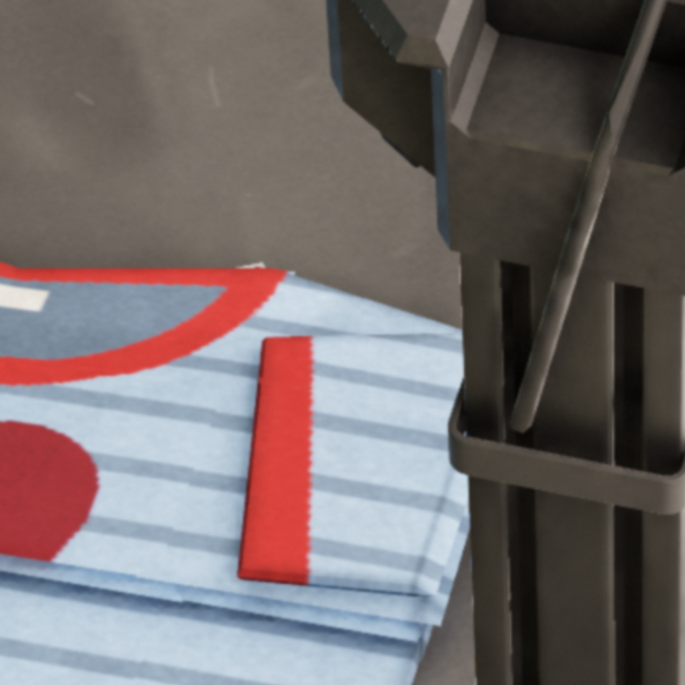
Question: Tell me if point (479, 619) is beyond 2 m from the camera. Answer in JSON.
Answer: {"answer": false}

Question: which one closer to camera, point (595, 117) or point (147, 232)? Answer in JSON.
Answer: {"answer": "point (595, 117)"}

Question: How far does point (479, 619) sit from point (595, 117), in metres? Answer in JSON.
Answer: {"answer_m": 0.143}

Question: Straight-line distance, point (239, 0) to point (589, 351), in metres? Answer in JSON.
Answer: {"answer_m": 0.767}

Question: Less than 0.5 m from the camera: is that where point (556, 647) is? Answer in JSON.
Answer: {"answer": false}

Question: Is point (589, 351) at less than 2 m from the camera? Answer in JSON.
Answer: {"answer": true}

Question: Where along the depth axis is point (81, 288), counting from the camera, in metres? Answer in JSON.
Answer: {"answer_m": 1.606}

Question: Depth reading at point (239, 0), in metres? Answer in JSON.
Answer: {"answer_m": 1.729}

